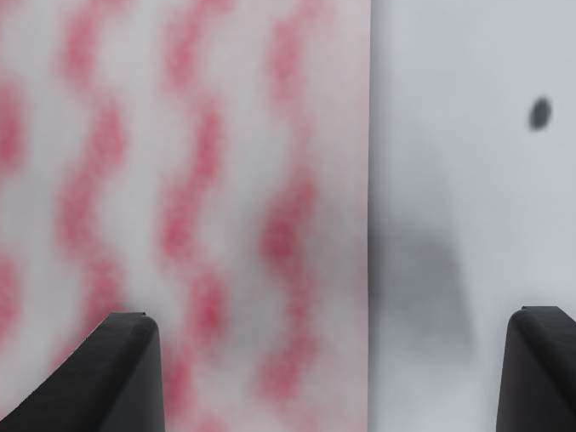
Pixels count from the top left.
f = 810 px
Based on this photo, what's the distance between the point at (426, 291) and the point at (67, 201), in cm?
5.3 centimeters
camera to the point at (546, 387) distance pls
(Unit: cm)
8.2 centimeters
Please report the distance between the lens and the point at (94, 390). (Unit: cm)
8.0 centimeters
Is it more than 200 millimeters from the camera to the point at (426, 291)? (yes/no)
No
